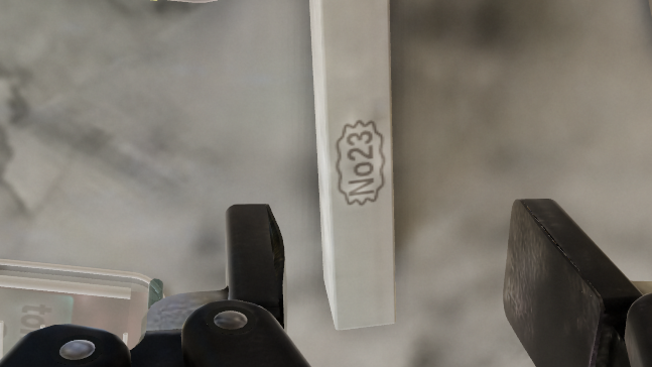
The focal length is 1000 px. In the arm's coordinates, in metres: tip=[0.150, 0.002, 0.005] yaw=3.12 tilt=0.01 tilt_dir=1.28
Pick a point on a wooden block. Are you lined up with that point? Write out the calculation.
Wooden block: at (367, 164)
Going straight down, the gripper lands at: (362, 186)
Gap right in the picture ~ 0.001 m
Gap up in the picture ~ 0.004 m
Picture right, in the arm's axes = (cos(yaw), sin(yaw)) = (cos(3.12), sin(3.12)) = (-1.000, 0.022)
Picture up, in the arm's axes = (-sin(yaw), cos(yaw)) = (-0.022, -1.000)
Move = gap right * picture right + gap up * picture up = 0.001 * (-1.000, 0.022) + 0.004 * (-0.022, -1.000) = (-0.001, -0.004) m
New position = tip + move = (0.150, 0.002) + (-0.001, -0.004) = (0.149, -0.002) m
Length of the move = sqrt((-0.001)**2 + (-0.004)**2) = 0.004 m
Lined up (within 0.02 m)? 0.004 < 0.02, so yes
